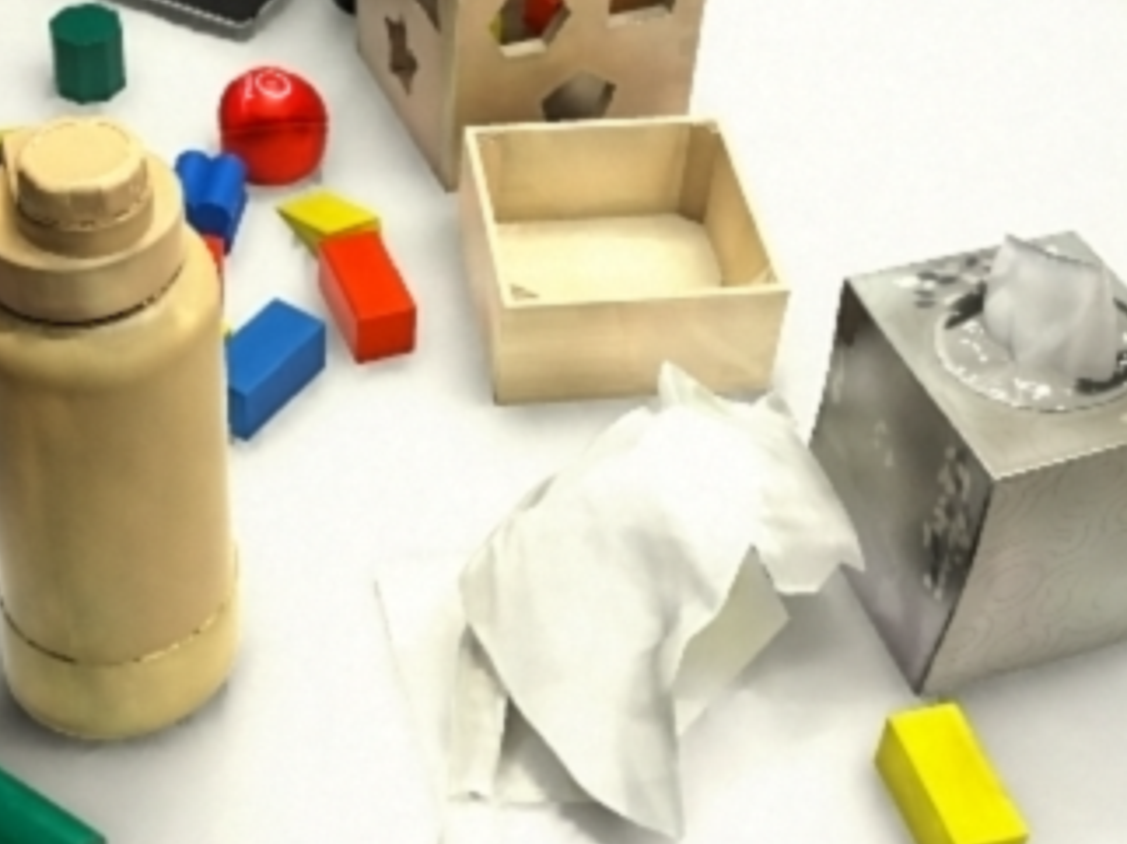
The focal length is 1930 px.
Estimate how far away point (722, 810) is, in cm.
73.1
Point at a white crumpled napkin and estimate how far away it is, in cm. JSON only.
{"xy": [649, 579], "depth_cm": 73.7}
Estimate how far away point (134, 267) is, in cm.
61.2
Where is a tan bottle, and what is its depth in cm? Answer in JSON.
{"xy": [124, 414], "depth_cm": 63.3}
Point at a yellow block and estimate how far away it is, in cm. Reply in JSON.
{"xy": [978, 831], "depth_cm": 69.4}
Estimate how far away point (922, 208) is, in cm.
101.3
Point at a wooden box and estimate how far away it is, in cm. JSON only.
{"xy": [600, 211], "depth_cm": 98.9}
